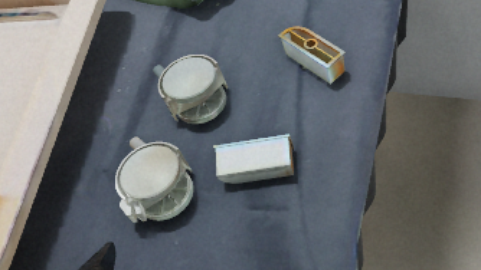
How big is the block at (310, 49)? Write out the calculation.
Physical size: about 6.1 cm
Edges: (283, 31), (343, 71)
Apparent size = sqrt((343 - 283)^2 + (71 - 31)^2) = 72 px
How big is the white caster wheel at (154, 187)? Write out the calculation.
Physical size: about 5.5 cm
Edges: (154, 142), (154, 219)
Apparent size = 219 - 142 = 77 px
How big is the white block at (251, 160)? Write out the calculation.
Physical size: about 5.5 cm
Edges: (216, 166), (292, 154)
Apparent size = sqrt((292 - 216)^2 + (166 - 154)^2) = 77 px
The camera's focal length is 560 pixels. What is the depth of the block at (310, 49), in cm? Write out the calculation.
Distance = focal length * physical size / apparent size = 560 * 6.1 / 72 = 47.4 cm
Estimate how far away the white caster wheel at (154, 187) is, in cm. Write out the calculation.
Distance = focal length * physical size / apparent size = 560 * 5.5 / 77 = 40.0 cm
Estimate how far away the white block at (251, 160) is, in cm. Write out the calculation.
Distance = focal length * physical size / apparent size = 560 * 5.5 / 77 = 40.0 cm
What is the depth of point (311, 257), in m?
0.373
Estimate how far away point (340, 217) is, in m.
0.387
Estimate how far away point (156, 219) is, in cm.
39.9
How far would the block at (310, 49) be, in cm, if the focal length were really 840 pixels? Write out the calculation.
Distance = focal length * physical size / apparent size = 840 * 6.1 / 72 = 71.2 cm
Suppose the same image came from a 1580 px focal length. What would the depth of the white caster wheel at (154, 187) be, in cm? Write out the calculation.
Distance = focal length * physical size / apparent size = 1580 * 5.5 / 77 = 112.9 cm
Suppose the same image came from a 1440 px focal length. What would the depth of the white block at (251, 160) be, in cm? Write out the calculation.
Distance = focal length * physical size / apparent size = 1440 * 5.5 / 77 = 102.9 cm
